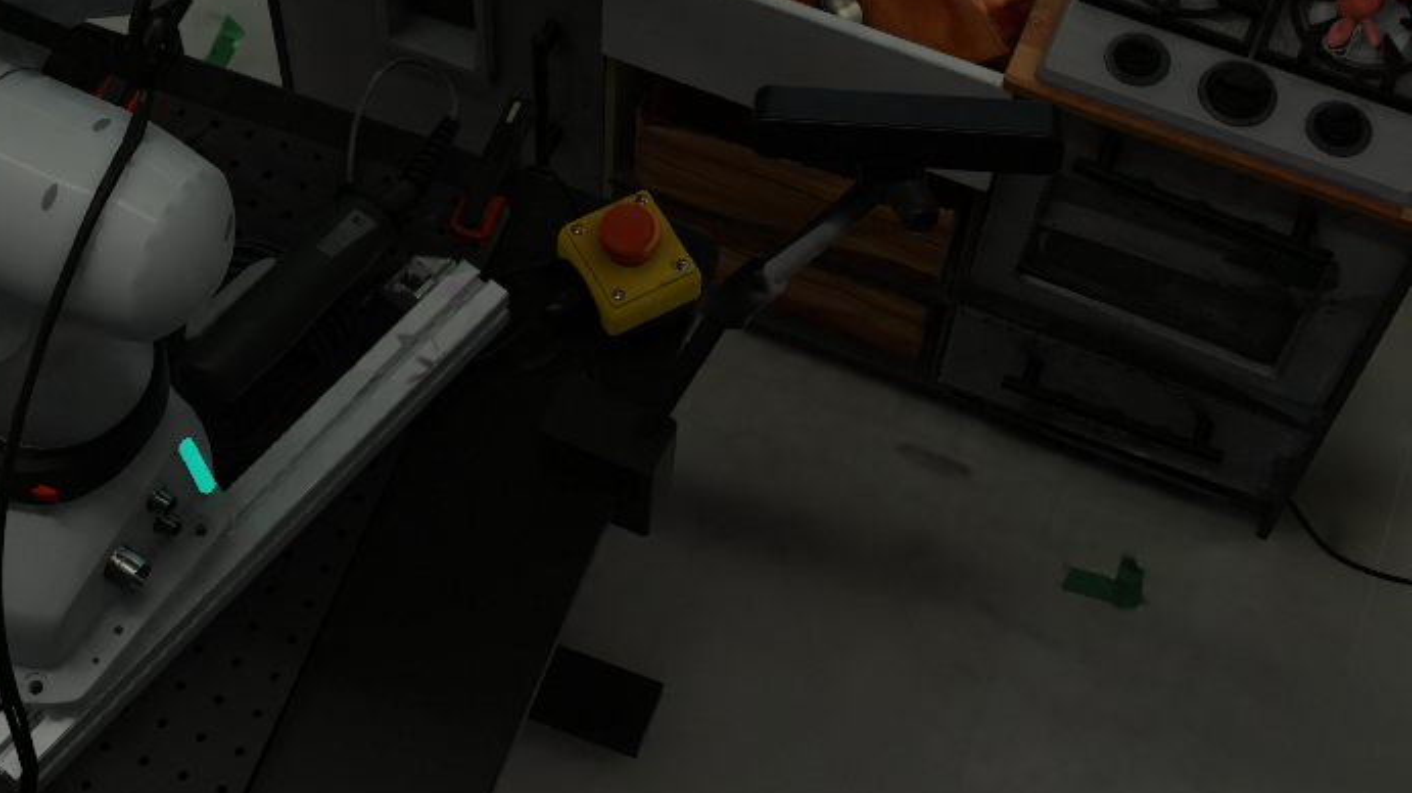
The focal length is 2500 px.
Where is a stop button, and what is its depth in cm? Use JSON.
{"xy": [630, 293], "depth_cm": 161.1}
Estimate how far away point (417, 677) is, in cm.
153.6
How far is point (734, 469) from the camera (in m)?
2.39
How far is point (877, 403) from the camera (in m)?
2.43
